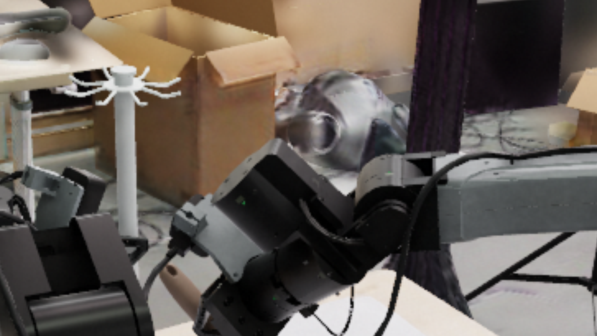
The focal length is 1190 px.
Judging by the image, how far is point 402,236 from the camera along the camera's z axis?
2.923ft

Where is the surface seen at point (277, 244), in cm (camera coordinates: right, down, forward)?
(-1.7, 5.9, 92.3)

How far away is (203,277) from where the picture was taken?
120.52 inches

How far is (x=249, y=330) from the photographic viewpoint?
3.237ft

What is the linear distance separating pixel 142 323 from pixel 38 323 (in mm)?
70

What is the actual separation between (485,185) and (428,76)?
1.52m

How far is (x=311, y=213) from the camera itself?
36.32 inches

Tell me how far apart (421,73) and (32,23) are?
923mm

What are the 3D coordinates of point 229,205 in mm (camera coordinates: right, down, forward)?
(-53, 28, 916)

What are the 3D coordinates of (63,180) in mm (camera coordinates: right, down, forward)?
(-222, 11, 1118)

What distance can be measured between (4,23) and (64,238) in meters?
1.93

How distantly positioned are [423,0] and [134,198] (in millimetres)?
1311

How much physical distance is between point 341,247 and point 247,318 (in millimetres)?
115

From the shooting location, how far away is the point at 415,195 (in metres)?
0.89

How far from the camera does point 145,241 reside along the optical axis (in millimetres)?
1205

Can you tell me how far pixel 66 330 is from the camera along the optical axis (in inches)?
30.50

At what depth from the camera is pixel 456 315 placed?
5.454ft

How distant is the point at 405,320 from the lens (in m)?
1.64
